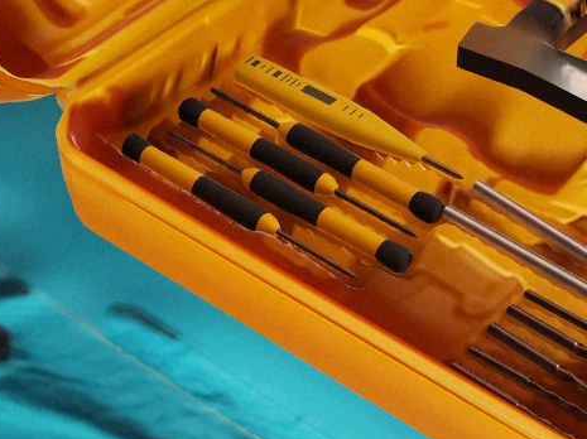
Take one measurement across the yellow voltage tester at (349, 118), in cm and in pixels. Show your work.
Real size ≈ 1.6 cm
Opposite edges: (341, 137), (357, 104)
Size in pixels = √((357 - 341)² + (137 - 104)²) = 37 px
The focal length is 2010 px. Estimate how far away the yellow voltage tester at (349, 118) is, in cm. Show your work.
Distance from the camera = focal length × real size / size in pixels = 2010 × 1.6 / 37 = 86.9 cm
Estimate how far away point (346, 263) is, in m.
0.787
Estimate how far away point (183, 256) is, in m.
0.769
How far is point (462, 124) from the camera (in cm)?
84.1
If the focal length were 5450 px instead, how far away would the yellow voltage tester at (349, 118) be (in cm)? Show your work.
Distance from the camera = focal length × real size / size in pixels = 5450 × 1.6 / 37 = 235.7 cm
